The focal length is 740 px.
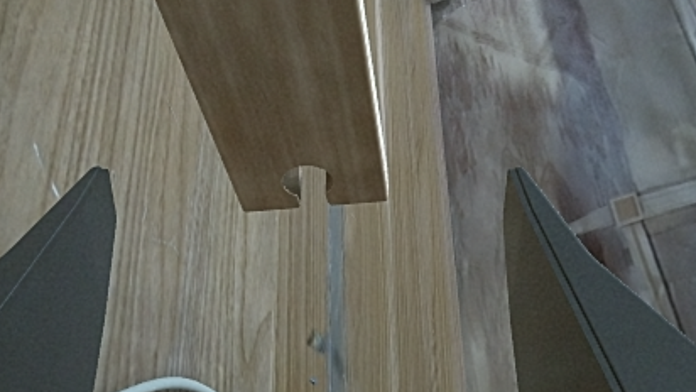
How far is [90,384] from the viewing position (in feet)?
0.43

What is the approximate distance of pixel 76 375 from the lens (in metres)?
0.13

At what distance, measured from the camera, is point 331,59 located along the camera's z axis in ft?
0.50

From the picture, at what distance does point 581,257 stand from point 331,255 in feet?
1.35

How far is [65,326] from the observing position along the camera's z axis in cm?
12.0

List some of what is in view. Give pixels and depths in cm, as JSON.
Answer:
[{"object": "flat wooden board", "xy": [249, 36], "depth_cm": 14.7}]

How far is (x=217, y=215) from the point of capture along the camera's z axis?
40.2 centimetres

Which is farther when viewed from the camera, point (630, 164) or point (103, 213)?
point (630, 164)

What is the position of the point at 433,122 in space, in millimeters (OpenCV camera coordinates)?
(96, -83, 828)

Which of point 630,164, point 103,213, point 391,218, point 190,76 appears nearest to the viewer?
point 103,213

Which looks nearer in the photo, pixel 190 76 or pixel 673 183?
pixel 190 76

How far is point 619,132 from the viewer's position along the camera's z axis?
0.72 meters

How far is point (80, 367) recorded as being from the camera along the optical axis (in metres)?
0.13

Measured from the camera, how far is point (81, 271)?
0.411 feet

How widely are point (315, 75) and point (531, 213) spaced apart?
2.27 inches

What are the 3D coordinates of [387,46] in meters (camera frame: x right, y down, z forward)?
(0.040, -0.152, 0.740)

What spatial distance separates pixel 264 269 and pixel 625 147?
0.43 meters

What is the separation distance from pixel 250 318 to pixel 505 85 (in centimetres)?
51.4
